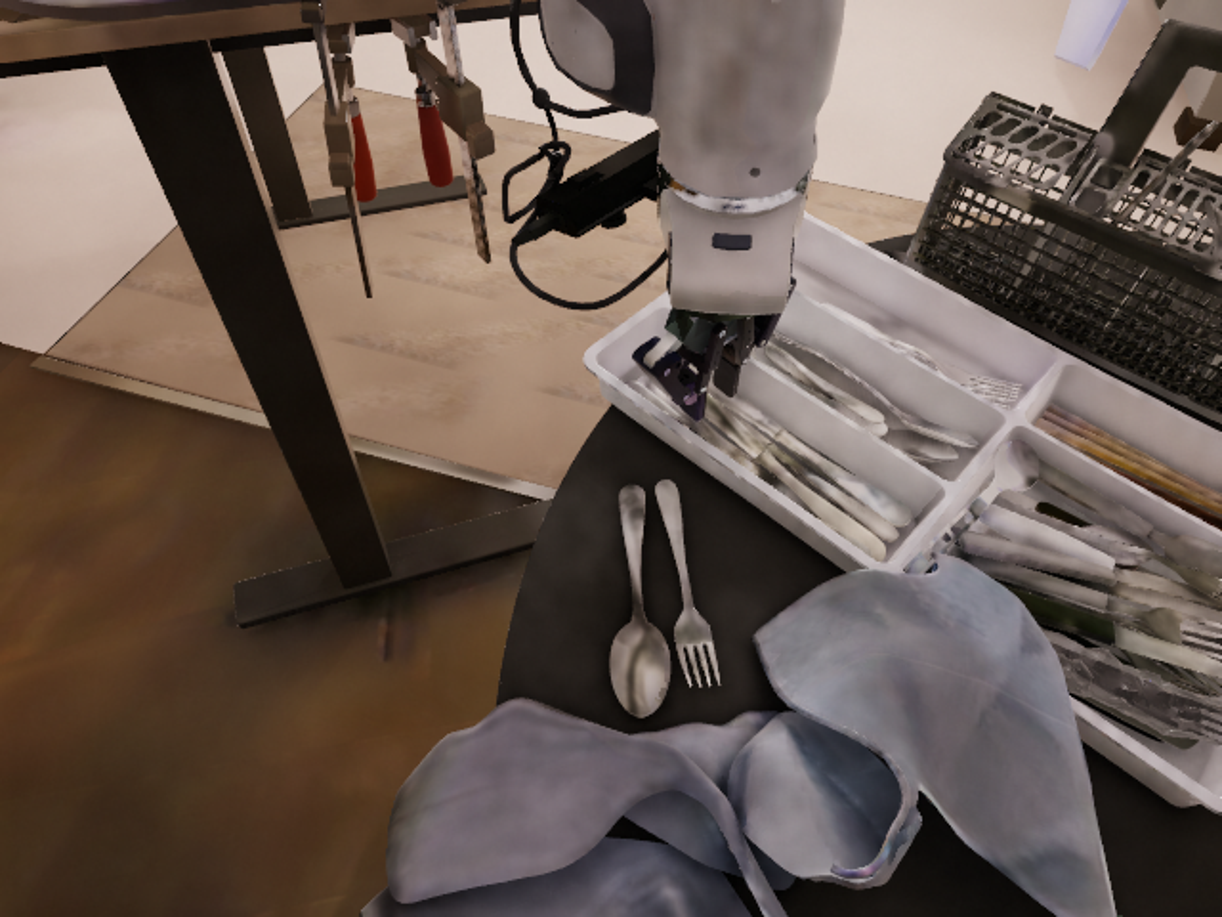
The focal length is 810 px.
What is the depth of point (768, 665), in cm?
51.7
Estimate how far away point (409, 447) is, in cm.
154.1
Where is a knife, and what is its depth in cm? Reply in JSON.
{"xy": [827, 516], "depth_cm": 58.7}
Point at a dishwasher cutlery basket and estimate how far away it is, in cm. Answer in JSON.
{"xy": [1173, 46], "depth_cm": 59.6}
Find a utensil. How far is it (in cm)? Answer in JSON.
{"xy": [1213, 587], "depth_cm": 53.8}
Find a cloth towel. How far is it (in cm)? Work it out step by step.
Location: (499, 805)
Edges: (449, 734), (1078, 734)
Size in the image = 1078 - 449 = 629 px
Physical size ~ 36.2 cm
Depth = focal length * physical size / size in the image = 810 * 36.2 / 629 = 46.6 cm
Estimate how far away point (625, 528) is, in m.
0.585
